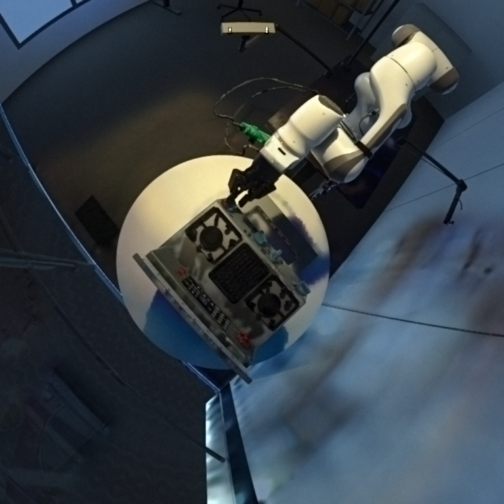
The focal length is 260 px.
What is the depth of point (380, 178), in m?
1.169
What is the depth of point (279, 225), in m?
1.015
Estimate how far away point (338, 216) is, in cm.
232.1
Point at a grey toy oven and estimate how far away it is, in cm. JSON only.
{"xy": [230, 282], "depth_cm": 64.3}
